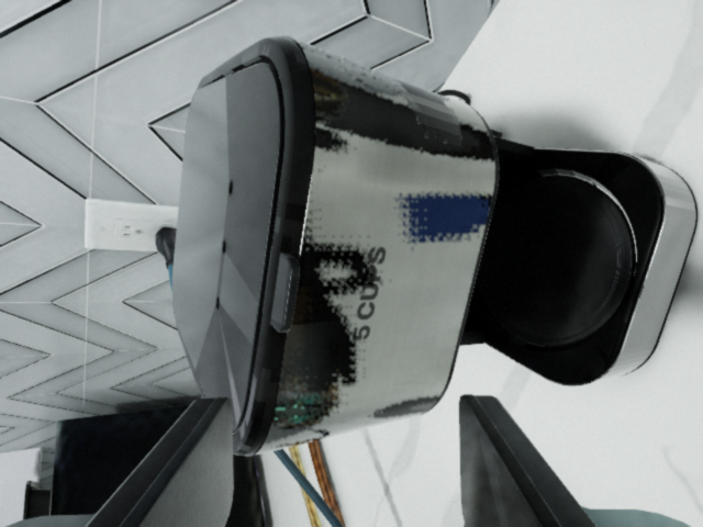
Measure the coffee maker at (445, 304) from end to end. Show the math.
Physical size ≈ 26.8 cm
Endpoints: (178, 218), (640, 367)
Apparent size = √((640 − 178)² + (367 − 218)²) = 485 px
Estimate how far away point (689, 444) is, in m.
0.247
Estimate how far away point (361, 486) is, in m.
0.533
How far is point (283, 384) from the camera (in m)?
0.128
